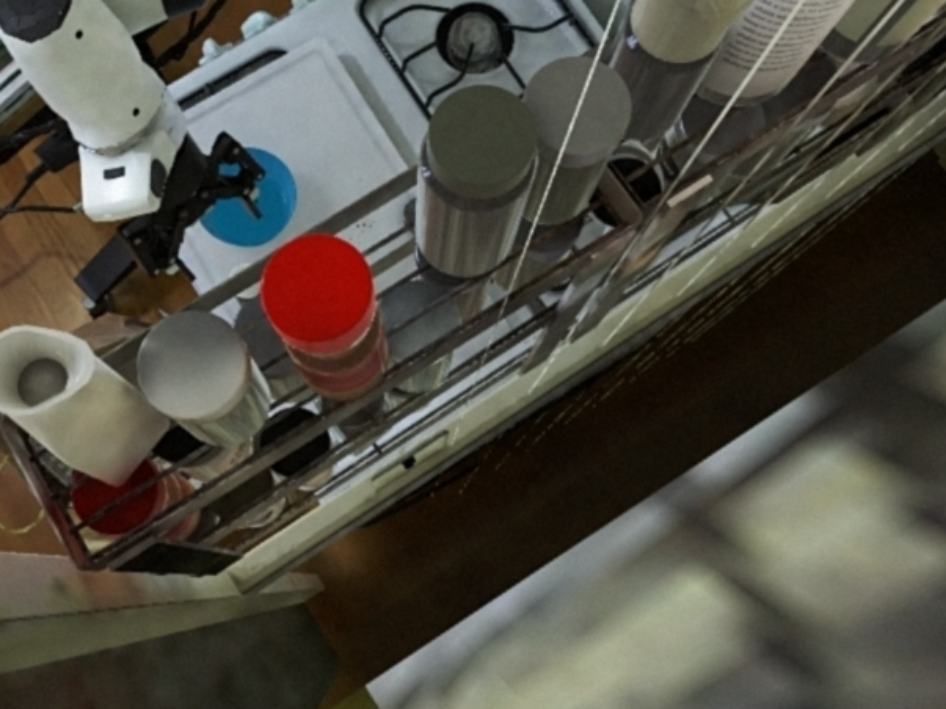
Question: Tell me how wide the seasoning jar at (196, 391) is. [centimeters]
Answer: About 4 centimetres.

Question: Tell me the width of the spice bottle at (501, 159) in the real world. [centimeters]
Answer: About 5 centimetres.

Question: How far is the white pitcher at (83, 396) located from the spice bottle at (501, 159) (centimeters)?
Answer: About 18 centimetres.

